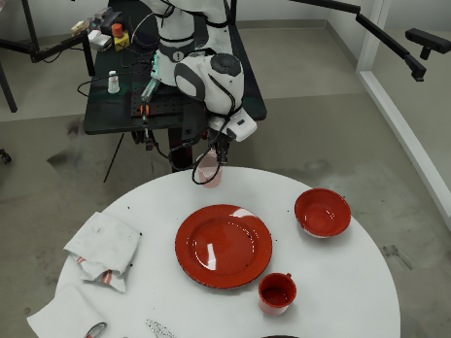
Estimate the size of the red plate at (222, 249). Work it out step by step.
Physical size ≈ 25.7 cm
Edge pixels: (174, 246), (271, 246)
Size in pixels = 271 - 174 = 97 px
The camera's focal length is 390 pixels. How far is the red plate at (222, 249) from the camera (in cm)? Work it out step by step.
Depth = focal length * physical size / size in pixels = 390 * 25.7 / 97 = 103.3 cm
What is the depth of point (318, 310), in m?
0.893
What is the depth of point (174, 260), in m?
0.989
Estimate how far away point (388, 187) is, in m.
2.114
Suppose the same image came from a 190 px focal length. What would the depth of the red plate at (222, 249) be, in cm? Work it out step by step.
Depth = focal length * physical size / size in pixels = 190 * 25.7 / 97 = 50.3 cm
